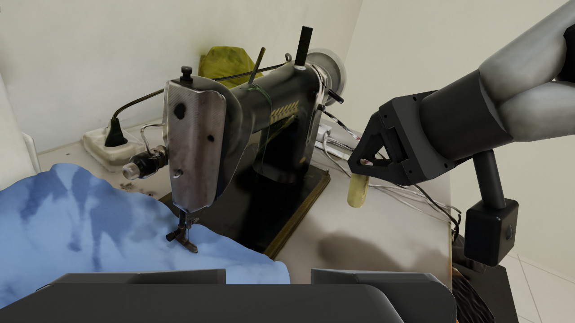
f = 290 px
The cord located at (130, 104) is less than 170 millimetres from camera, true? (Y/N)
N
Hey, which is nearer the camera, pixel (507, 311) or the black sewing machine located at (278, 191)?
the black sewing machine located at (278, 191)
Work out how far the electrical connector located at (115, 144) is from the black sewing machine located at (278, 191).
263 millimetres
